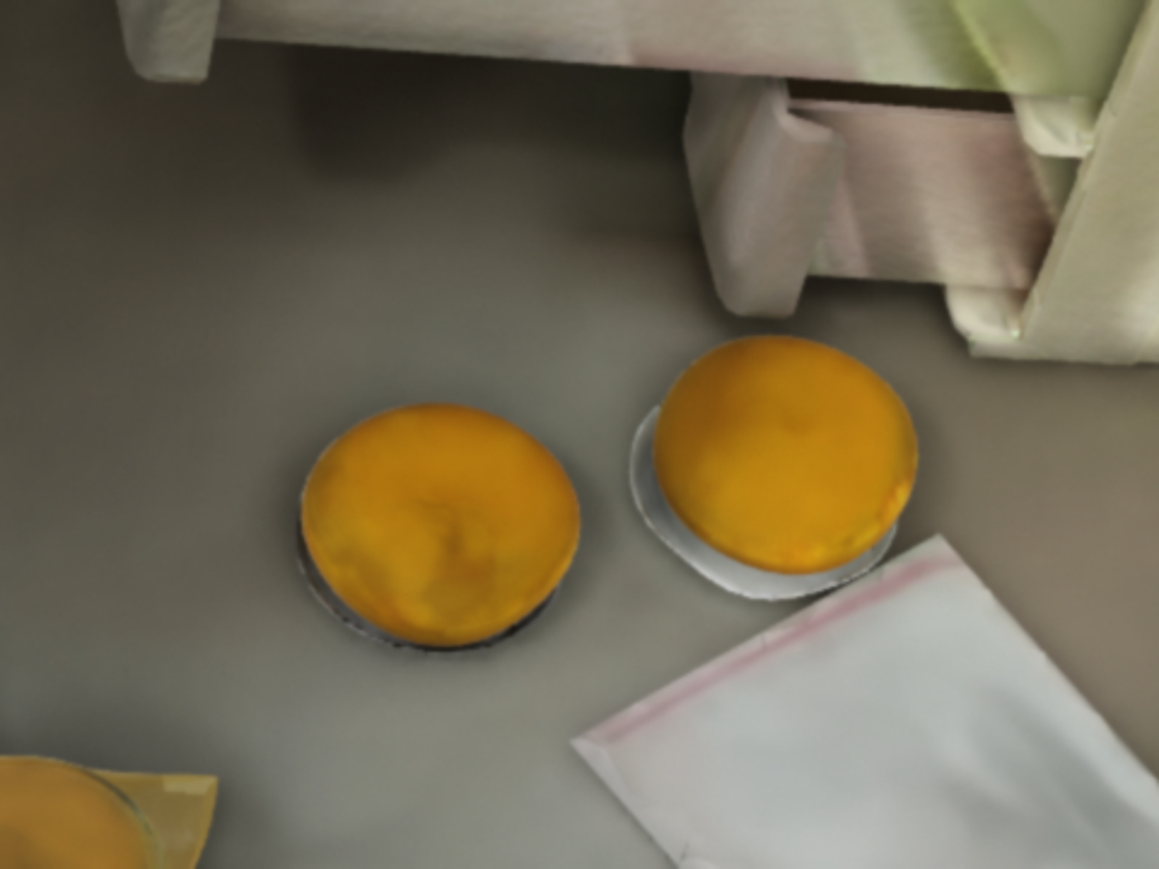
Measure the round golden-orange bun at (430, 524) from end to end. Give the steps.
Physical size ≈ 8.5 cm
Edges: (311, 470), (559, 583)
Size in pixels = √((559 - 311)² + (583 - 470)²) = 273 px
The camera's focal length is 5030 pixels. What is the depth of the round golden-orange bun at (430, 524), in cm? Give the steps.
Depth = focal length × physical size / size in pixels = 5030 × 8.5 / 273 = 156.6 cm
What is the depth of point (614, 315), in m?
1.678
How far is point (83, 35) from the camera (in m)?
1.706
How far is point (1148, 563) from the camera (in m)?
1.661
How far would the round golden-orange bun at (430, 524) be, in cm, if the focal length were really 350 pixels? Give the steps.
Depth = focal length × physical size / size in pixels = 350 × 8.5 / 273 = 10.9 cm
